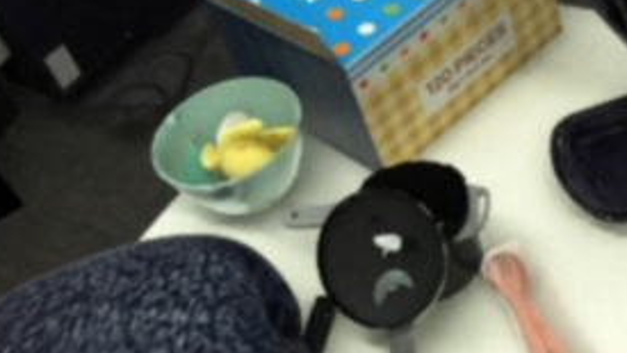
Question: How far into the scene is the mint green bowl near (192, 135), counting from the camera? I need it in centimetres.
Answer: 120.4 cm

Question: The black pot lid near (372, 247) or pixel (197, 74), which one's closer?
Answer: the black pot lid near (372, 247)

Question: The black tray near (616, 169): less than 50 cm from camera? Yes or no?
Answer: no

